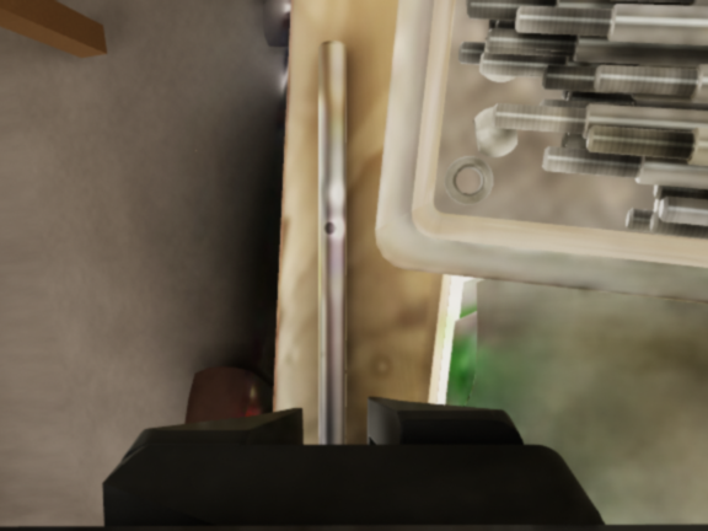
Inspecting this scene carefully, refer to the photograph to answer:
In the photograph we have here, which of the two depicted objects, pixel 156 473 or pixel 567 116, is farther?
pixel 567 116

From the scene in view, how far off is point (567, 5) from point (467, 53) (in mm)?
29

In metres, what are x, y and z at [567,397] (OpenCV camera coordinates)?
(0.048, 0.030, 0.141)

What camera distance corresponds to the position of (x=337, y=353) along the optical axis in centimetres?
18.1

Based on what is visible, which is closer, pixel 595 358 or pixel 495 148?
pixel 595 358

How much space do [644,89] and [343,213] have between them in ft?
0.269

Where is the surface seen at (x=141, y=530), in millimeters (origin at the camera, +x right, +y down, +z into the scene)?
(-26, 32, 77)

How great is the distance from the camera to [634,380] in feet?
0.454

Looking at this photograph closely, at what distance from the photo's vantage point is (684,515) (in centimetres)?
14.0

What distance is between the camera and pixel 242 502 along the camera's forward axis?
89 millimetres

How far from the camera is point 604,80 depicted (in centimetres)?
14.2

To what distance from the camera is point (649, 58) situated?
0.478ft

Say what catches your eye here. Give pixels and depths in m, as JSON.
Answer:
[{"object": "silver rod", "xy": [327, 209], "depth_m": 0.177}, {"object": "small metal ring", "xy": [462, 198], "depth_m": 0.170}]

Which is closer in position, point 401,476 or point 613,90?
point 401,476

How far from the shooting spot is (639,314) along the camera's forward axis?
0.136m

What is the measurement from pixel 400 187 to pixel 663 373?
7.9 centimetres

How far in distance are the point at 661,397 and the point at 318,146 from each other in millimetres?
108

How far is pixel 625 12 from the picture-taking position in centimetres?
13.8
